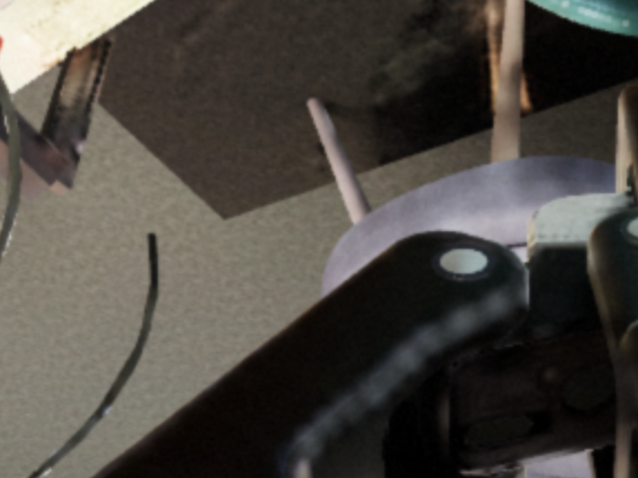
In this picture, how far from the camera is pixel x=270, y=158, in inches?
77in
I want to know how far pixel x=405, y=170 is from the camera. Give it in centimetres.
193cm
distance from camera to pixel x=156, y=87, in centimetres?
186cm
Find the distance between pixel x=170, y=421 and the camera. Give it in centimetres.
10cm
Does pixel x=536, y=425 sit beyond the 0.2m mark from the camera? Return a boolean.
false
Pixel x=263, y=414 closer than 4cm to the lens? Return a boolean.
false
